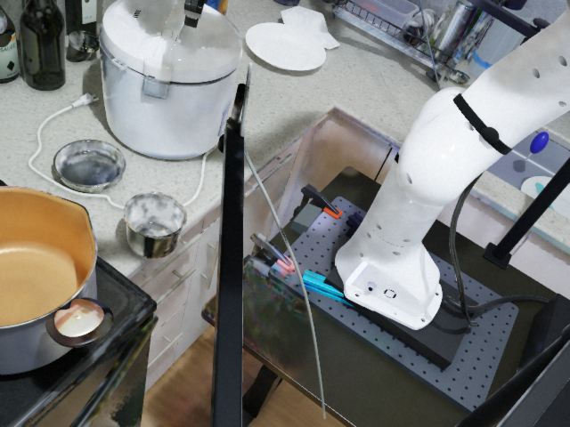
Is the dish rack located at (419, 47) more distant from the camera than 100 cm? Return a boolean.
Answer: true
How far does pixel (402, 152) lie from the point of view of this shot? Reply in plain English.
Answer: Seen from the camera, pixel (402, 152) lies at a depth of 80.3 cm.
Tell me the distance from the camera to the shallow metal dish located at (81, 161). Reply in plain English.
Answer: The distance between the lens and the shallow metal dish located at (81, 161) is 107.8 cm.
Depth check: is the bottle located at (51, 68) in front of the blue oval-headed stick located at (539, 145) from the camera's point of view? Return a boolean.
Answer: true
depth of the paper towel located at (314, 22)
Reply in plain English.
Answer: The distance from the camera to the paper towel located at (314, 22) is 162.3 cm.
